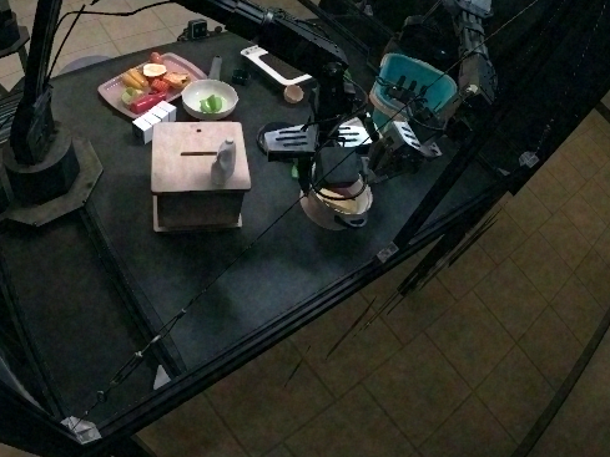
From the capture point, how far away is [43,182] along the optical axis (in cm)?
60.2

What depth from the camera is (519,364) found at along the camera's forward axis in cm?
159.3

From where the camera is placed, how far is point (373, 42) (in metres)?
1.235

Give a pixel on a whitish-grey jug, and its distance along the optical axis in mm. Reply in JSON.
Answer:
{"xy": [221, 163], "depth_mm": 606}

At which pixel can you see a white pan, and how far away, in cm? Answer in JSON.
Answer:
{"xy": [210, 84], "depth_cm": 90.1}

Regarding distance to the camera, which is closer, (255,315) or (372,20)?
(255,315)

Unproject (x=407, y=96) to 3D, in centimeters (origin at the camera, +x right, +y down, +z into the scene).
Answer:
(16.1, -21.5, 66.5)

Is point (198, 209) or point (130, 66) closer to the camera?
point (198, 209)

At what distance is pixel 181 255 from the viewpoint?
677mm

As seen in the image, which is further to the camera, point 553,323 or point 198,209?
point 553,323

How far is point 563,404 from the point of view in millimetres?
1409

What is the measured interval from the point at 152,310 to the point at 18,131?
33.5cm

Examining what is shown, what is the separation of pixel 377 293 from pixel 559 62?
105.8 cm

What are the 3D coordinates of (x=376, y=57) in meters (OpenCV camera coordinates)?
(0.187, -0.474, 1.125)

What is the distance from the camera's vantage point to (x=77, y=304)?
1.928 feet

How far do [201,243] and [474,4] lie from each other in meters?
0.682

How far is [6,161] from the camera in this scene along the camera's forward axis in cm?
57.7

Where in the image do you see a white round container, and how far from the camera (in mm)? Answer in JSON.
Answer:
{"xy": [318, 212], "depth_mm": 685}

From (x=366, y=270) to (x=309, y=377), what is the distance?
0.785 m

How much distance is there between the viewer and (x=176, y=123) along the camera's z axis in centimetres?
68.8
